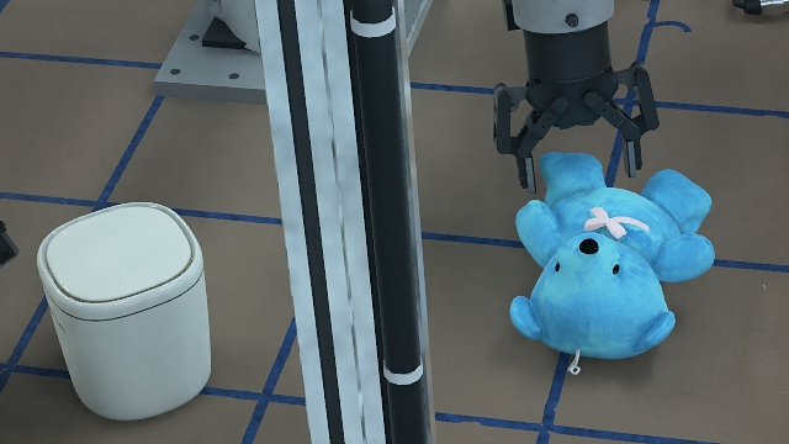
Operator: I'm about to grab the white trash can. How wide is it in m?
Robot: 0.13
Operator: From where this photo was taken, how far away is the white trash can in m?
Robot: 1.65
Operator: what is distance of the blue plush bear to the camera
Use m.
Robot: 1.70
